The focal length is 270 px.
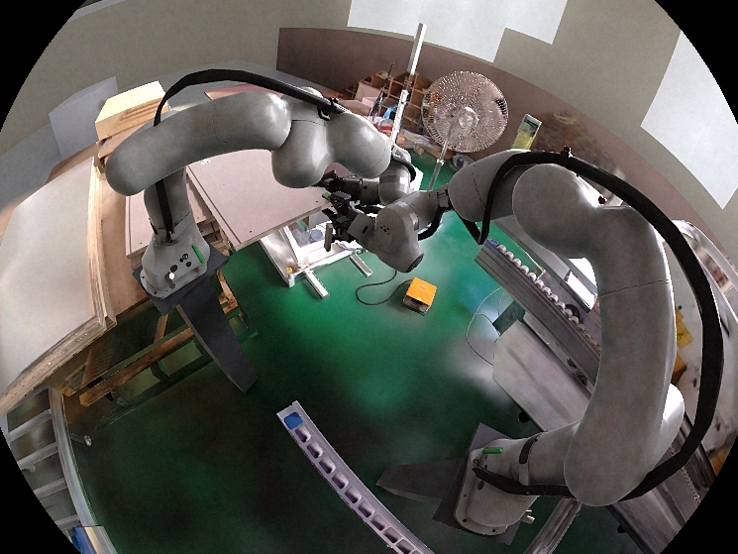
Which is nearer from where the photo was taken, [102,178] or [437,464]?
[437,464]

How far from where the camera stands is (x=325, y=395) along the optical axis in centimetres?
137.8

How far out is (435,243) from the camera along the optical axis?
233.8cm

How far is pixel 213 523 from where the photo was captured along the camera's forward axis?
0.795 m

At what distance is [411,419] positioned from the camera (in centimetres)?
136.5

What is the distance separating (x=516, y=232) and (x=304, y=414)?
1029 mm

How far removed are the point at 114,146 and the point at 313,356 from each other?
1933 mm

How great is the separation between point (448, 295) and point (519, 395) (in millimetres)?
911

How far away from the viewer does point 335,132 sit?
46.9cm

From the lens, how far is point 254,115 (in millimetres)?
361

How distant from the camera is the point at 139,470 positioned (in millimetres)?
832

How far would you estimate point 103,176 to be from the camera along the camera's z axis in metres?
1.145

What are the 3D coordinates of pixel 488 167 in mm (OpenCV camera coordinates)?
(189, -173, 383)

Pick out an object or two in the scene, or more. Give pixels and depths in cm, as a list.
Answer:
- orange foot pedal [417, 297]: 177.7 cm
- wide board [63, 273]: 52.5 cm
- pallet [120, 389]: 90.1 cm
- pedestal fan [457, 112]: 181.2 cm

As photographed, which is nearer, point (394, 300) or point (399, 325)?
point (399, 325)

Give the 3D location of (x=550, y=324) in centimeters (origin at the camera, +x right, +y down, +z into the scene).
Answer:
(67.2, 17.5, 85.5)

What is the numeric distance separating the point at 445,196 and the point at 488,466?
577 mm

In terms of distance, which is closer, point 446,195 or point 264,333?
point 446,195
